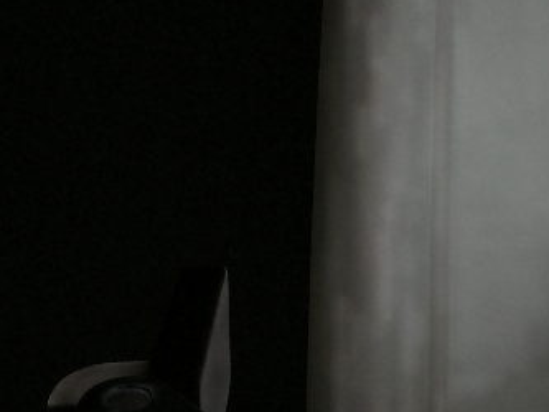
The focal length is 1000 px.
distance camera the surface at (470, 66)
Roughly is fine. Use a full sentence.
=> The range from the camera to the surface at (470, 66) is 17 cm.
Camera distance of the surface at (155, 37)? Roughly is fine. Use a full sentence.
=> The distance from the camera to the surface at (155, 37) is 34 cm.
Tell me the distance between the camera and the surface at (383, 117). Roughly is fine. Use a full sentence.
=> The distance between the lens and the surface at (383, 117) is 17 cm.
